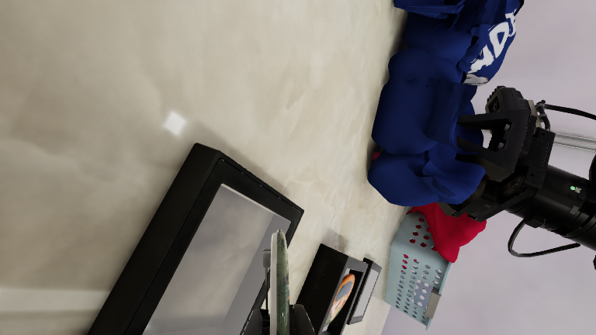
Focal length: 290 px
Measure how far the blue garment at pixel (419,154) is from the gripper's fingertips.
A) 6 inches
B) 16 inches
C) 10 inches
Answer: A)
